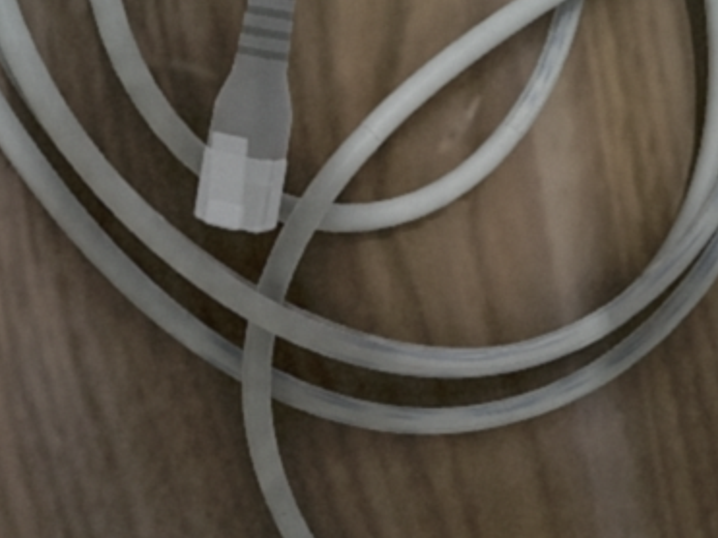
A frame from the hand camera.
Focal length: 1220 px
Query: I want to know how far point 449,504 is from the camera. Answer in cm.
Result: 24.0 cm
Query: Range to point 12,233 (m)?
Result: 0.198 m
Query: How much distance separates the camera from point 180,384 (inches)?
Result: 8.4 in
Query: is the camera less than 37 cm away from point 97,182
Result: yes
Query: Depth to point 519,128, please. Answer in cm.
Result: 23.0 cm
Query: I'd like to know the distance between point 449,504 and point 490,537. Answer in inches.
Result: 0.5 in
